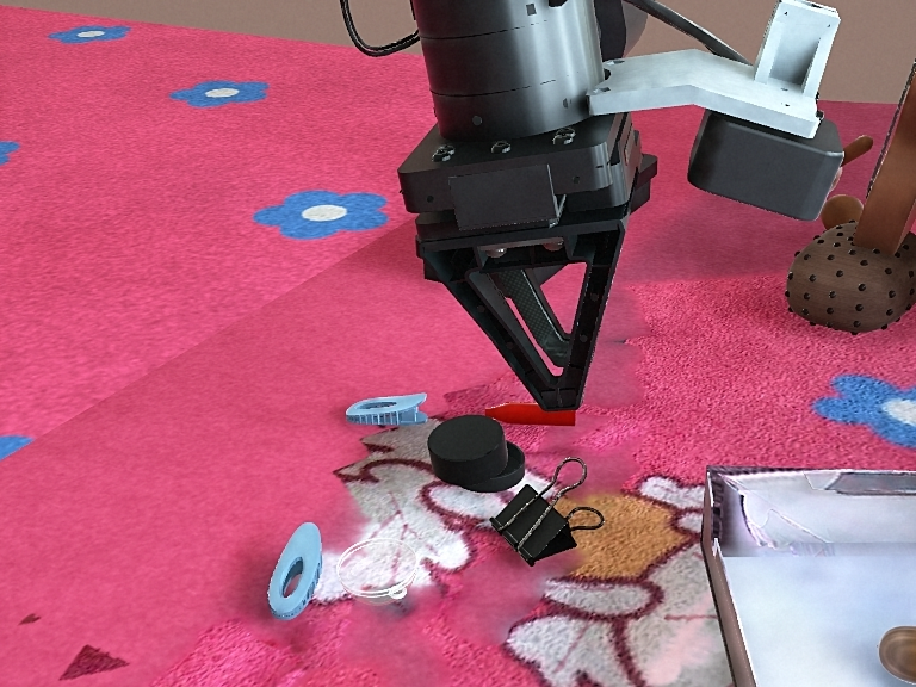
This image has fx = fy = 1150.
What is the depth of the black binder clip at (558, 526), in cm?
44.6
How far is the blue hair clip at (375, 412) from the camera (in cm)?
51.8
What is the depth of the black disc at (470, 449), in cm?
44.8
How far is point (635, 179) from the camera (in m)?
0.407
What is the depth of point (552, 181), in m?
0.340
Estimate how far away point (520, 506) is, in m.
0.439
